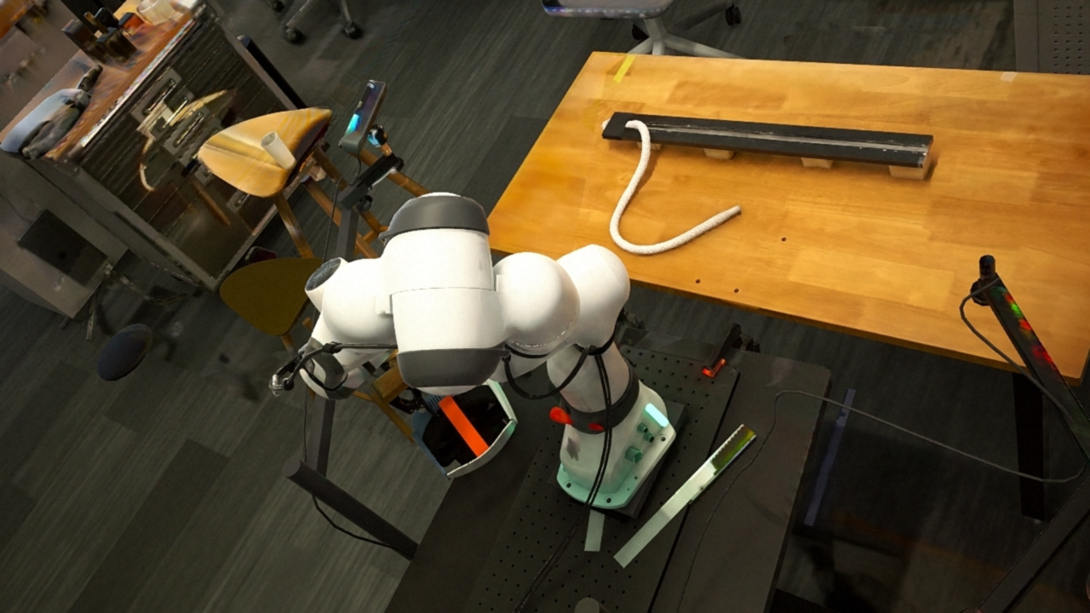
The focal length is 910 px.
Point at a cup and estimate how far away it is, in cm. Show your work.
Pixel: (275, 147)
Edges: (264, 135), (295, 165)
Size in pixels = sqrt((295 - 264)^2 + (165 - 135)^2) = 43 px
Actual size ≈ 11.2 cm
Distance = focal length * actual size / size in pixels = 910 * 11.2 / 43 = 237.0 cm
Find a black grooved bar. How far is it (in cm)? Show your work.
Pixel: (721, 141)
Edges: (602, 133), (930, 157)
Size in pixels = sqrt((930 - 602)^2 + (157 - 133)^2) = 329 px
Actual size ≈ 67.2 cm
Distance = focal length * actual size / size in pixels = 910 * 67.2 / 329 = 185.9 cm
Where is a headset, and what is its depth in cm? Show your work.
Pixel: (440, 449)
Edges: (420, 447), (509, 403)
Size in pixels = sqrt((509 - 420)^2 + (447 - 403)^2) = 99 px
Actual size ≈ 17.5 cm
Distance = focal length * actual size / size in pixels = 910 * 17.5 / 99 = 160.9 cm
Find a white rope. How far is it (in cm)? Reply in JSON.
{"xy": [716, 220], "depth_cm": 175.2}
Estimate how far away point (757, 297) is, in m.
1.631
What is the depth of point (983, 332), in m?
1.420
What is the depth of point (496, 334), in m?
0.977
